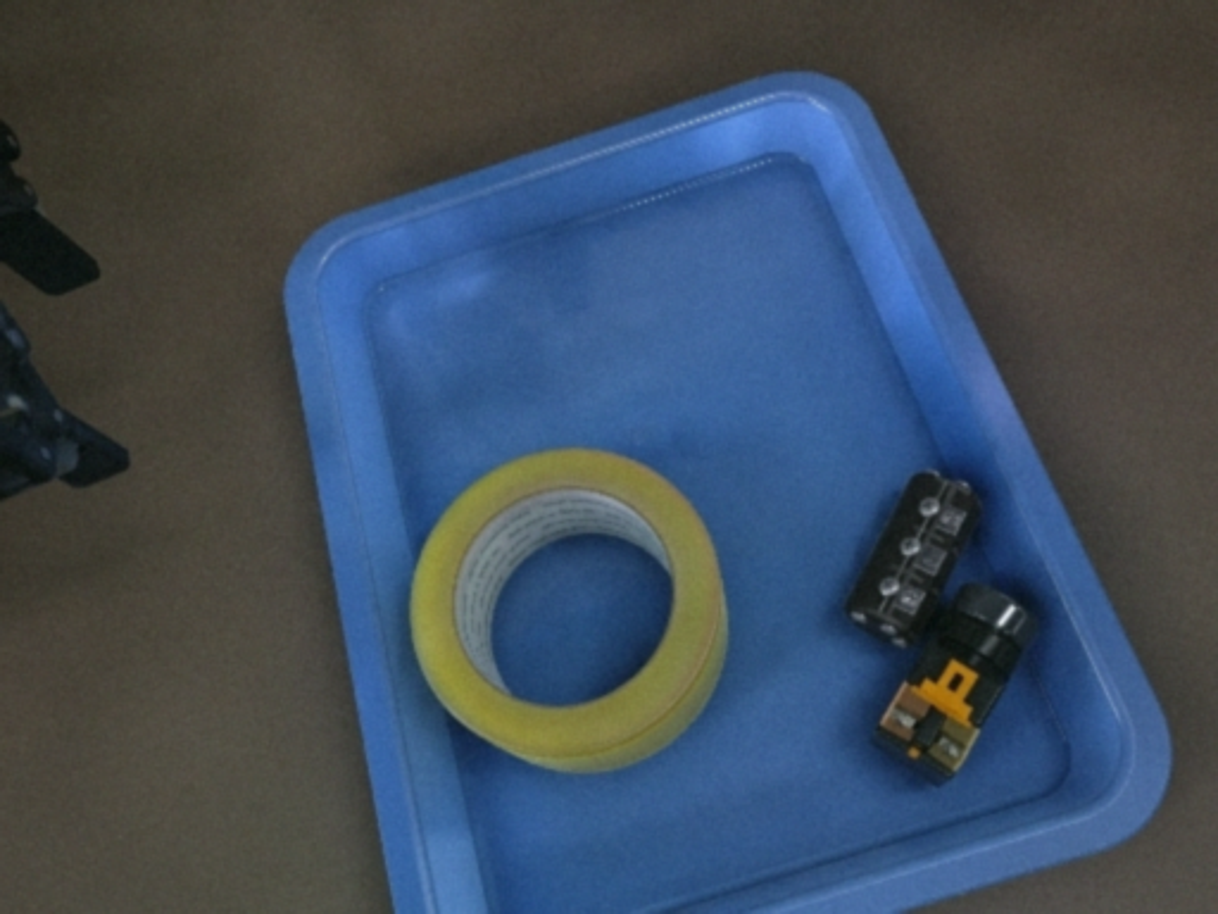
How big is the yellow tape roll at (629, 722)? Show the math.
Actual size ≈ 11.6 cm
Edge pixels: (430, 535), (718, 679)
Size in pixels = √((718 - 430)² + (679 - 535)²) = 322 px
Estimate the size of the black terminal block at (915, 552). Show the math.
Actual size ≈ 6.4 cm
Edge pixels: (873, 636), (953, 480)
Size in pixels = √((953 - 873)² + (636 - 480)²) = 175 px
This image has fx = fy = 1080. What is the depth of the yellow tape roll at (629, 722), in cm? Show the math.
Distance = focal length · actual size / size in pixels = 1080 · 11.6 / 322 = 38.9 cm
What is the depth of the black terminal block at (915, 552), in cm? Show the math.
Distance = focal length · actual size / size in pixels = 1080 · 6.4 / 175 = 39.5 cm
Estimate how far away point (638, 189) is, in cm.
49.0
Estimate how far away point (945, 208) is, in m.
0.474
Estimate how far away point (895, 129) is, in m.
0.493
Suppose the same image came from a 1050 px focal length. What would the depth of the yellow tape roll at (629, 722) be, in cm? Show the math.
Distance = focal length · actual size / size in pixels = 1050 · 11.6 / 322 = 37.8 cm
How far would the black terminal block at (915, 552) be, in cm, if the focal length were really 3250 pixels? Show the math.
Distance = focal length · actual size / size in pixels = 3250 · 6.4 / 175 = 118.9 cm
